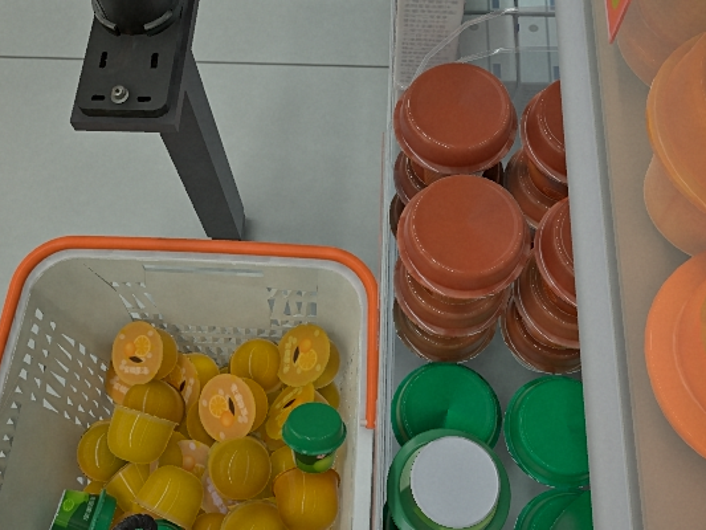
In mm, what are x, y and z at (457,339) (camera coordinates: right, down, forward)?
(57, 41, 410)

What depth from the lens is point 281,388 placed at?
0.801 metres

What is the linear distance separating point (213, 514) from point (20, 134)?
0.620 metres

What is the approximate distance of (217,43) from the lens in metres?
1.083

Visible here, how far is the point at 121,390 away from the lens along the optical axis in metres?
0.810

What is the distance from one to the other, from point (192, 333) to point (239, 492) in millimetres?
192

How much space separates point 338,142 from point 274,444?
1.431ft

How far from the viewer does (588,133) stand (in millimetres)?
221

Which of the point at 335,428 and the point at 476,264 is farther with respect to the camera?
the point at 335,428

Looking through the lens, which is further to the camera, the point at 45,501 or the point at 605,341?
the point at 45,501

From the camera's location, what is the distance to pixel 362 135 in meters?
1.014

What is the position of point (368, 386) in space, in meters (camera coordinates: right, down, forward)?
(0.013, 0.101, 0.625)

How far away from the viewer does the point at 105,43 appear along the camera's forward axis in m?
0.574

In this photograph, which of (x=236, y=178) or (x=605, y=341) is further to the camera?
(x=236, y=178)

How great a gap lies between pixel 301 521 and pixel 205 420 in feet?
0.462

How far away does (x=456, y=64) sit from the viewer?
14.22 inches

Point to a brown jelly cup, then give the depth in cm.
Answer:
[461, 97], 35.4 cm

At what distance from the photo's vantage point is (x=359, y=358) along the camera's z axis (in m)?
0.644
